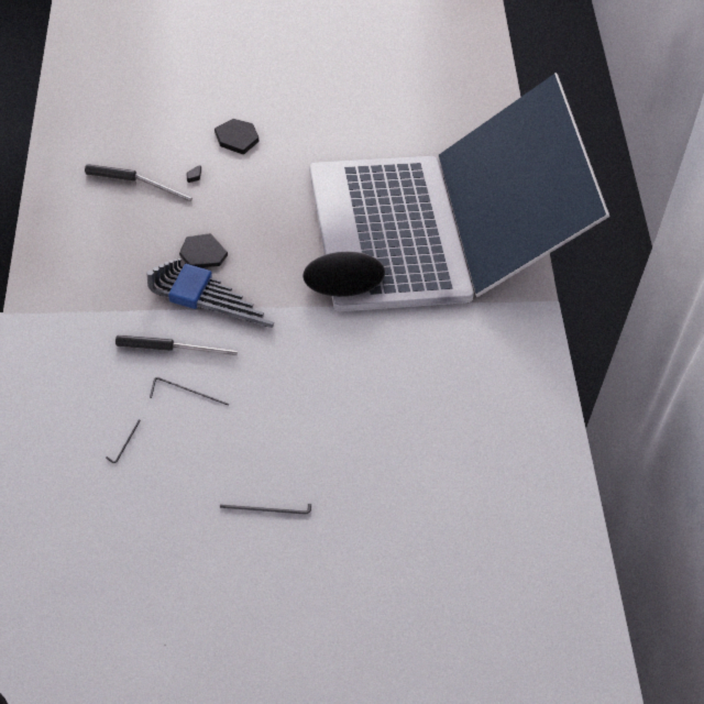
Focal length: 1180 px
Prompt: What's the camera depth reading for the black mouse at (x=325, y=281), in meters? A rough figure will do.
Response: ~1.4 m.

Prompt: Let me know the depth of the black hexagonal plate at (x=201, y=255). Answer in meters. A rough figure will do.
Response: ~1.5 m.

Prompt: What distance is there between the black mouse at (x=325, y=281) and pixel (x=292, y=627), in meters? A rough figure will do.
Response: ~0.4 m.

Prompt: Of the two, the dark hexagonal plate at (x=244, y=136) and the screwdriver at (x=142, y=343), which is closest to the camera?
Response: The screwdriver.

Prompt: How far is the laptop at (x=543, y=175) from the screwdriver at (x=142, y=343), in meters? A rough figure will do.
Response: ~0.5 m.

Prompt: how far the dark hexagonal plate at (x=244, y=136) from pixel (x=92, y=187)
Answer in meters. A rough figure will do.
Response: ~0.2 m.

